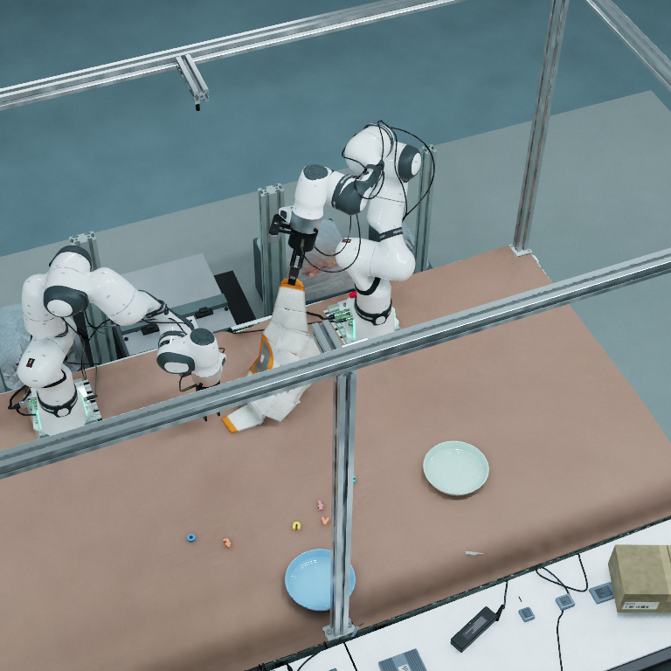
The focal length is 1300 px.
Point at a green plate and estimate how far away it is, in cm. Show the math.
Location: (470, 466)
Edge pixels: (423, 468), (489, 468)
Size in the image = 489 - 423 = 66 px
Actual size: about 19.7 cm
Depth = focal length * actual size / size in the image = 1300 * 19.7 / 66 = 388.0 cm
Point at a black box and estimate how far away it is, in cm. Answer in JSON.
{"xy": [483, 623], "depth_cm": 359.2}
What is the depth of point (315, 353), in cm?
399.5
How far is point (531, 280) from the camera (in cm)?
450.7
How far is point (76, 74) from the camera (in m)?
3.390
